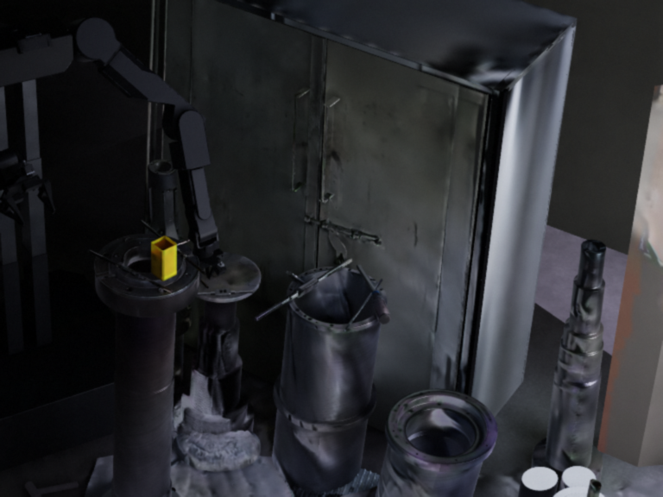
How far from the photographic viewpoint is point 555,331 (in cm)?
594.0

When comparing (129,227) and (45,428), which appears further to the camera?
(129,227)

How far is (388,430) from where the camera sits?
490.5 centimetres

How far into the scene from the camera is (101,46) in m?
4.68

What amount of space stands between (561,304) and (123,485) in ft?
6.19

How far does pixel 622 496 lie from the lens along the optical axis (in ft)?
17.39

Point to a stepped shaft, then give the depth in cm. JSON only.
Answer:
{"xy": [578, 375], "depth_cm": 506.2}

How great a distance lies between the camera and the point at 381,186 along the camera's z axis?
4927 mm

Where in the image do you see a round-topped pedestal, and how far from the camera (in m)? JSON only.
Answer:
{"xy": [209, 393], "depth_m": 5.248}

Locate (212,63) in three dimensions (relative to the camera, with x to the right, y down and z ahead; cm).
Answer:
(-35.0, -54.6, 502.6)

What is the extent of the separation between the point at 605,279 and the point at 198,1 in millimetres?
2051

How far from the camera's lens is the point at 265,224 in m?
5.26

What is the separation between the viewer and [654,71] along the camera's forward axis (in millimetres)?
5881

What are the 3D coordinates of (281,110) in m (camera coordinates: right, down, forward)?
(-0.145, -0.405, 4.976)

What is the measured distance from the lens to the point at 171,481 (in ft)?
16.51

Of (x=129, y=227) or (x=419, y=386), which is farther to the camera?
(x=129, y=227)

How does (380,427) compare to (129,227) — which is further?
(129,227)

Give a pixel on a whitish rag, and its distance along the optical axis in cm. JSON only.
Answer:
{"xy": [205, 449], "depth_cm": 526.7}

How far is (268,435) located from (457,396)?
2.338 ft

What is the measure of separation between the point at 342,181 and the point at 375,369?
0.68m
